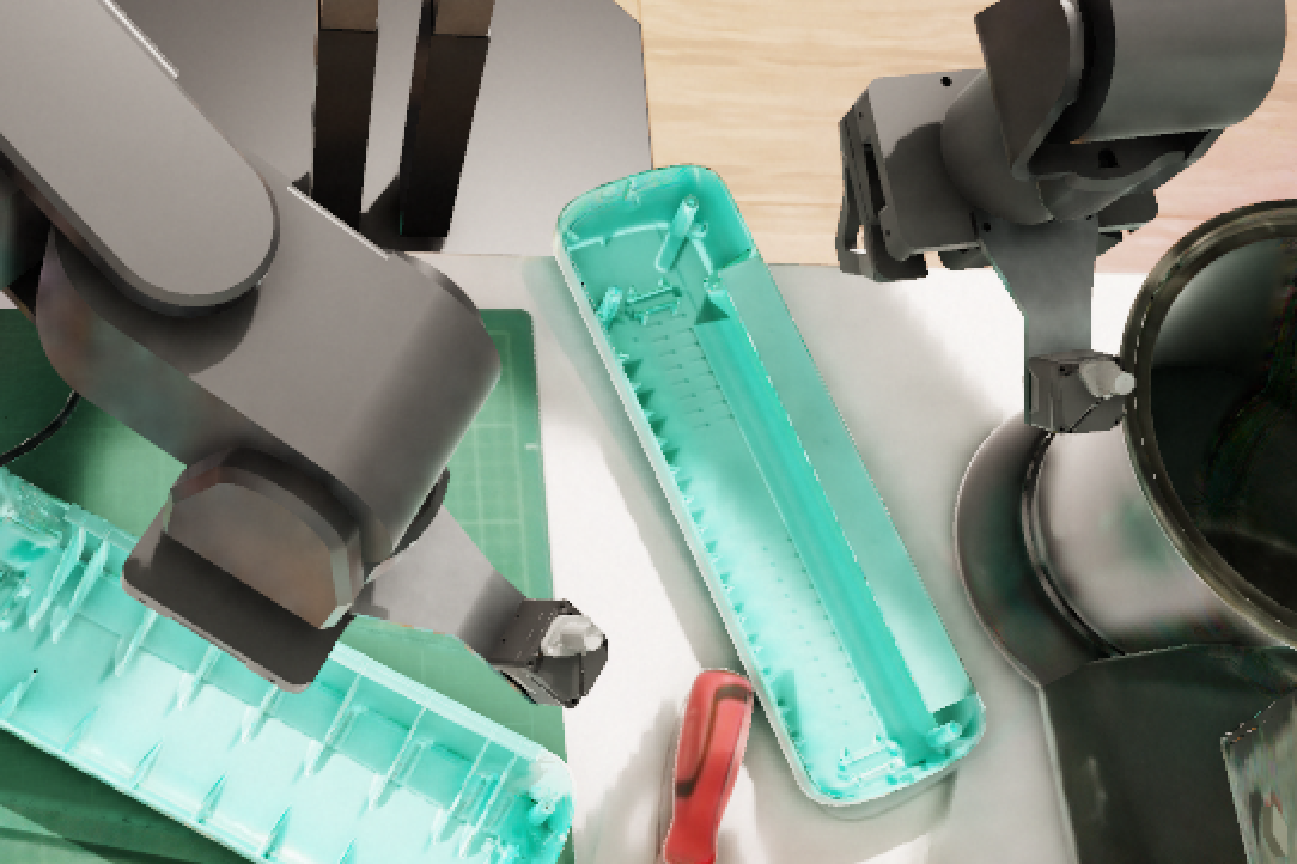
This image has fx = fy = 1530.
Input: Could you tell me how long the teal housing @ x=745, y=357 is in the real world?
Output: ~34.3 cm
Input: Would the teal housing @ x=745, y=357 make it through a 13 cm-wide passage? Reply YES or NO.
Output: YES
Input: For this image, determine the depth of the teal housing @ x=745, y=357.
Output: ~79.7 cm
